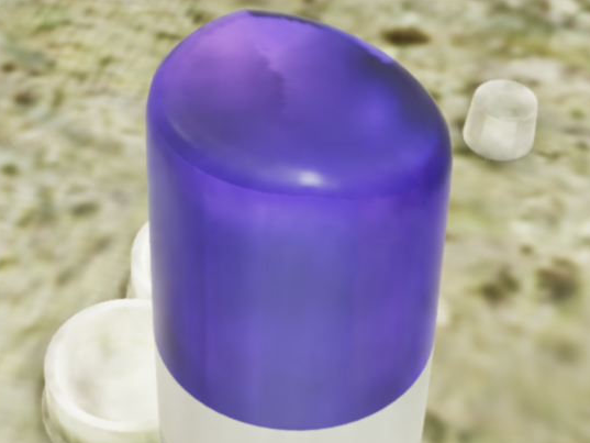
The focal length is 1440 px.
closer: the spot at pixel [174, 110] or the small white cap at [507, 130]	The spot at pixel [174, 110]
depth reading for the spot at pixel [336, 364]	16.1 centimeters
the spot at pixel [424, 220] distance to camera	15.4 centimeters
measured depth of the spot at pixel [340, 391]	16.4 centimeters
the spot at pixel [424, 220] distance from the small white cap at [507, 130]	17.0 centimeters
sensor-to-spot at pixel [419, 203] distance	15.1 centimeters
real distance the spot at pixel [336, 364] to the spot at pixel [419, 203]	2.2 centimeters
